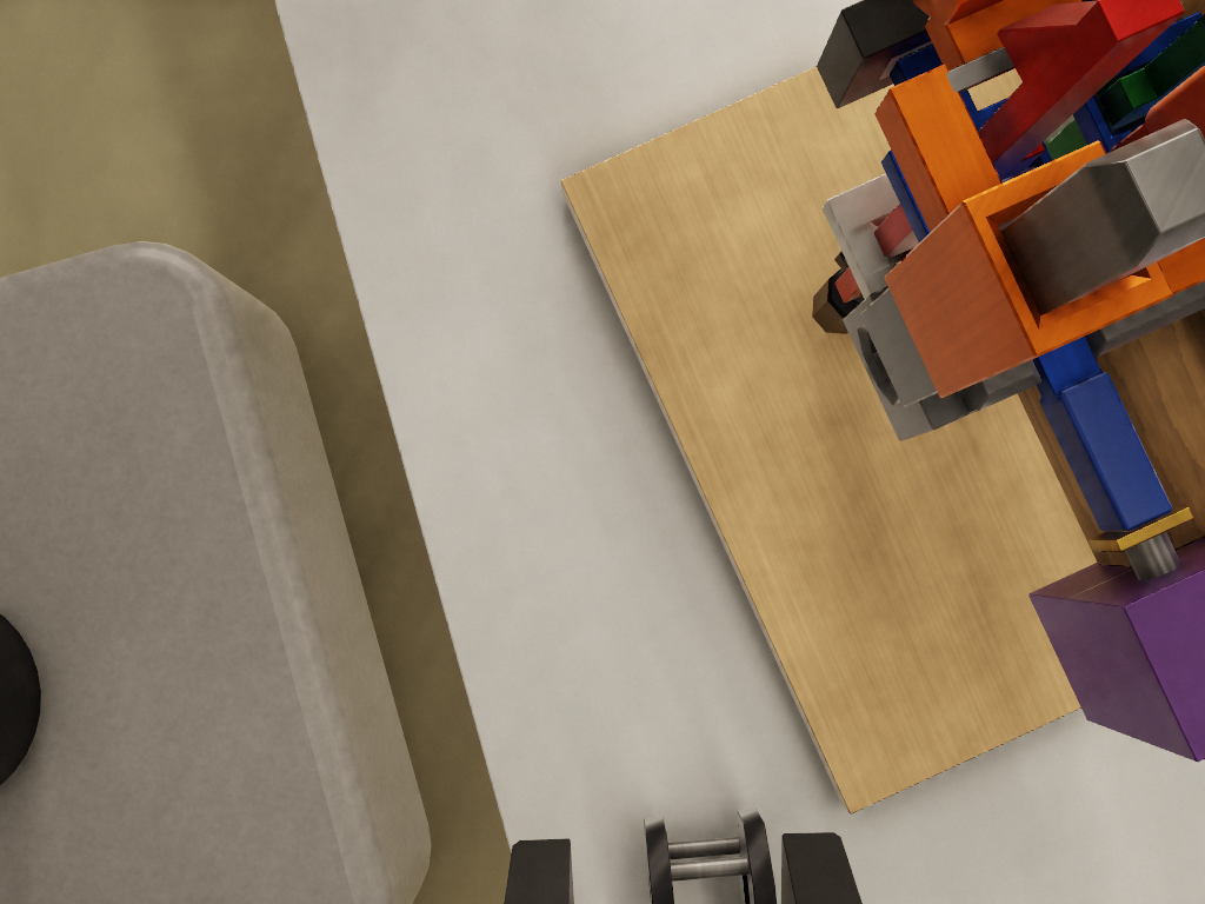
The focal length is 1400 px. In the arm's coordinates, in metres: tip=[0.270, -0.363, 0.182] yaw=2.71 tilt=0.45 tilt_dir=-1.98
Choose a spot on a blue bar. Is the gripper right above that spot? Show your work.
Blue bar: pixel (1105, 426)
Where the gripper would land: (642, 719)
Offset right in the image ≈ 0.063 m
Offset up in the image ≈ 0.061 m
Image right, in the arm's axes = (cos(yaw), sin(yaw)) = (cos(2.71), sin(2.71)) = (-0.908, 0.418)
Image up, in the arm's axes = (-sin(yaw), cos(yaw)) = (-0.418, -0.908)
Move = offset right · image right + offset up · image up = 0.063 · (-0.908, 0.418) + 0.061 · (-0.418, -0.908) = (-0.083, -0.029) m
Goal = tip + move = (0.270, -0.363) + (-0.083, -0.029) = (0.187, -0.392) m
Distance to move = √((-0.083)² + (-0.029)²) = 0.088 m
Lined up (within 0.02 m)? 0.088 ≥ 0.02, so no
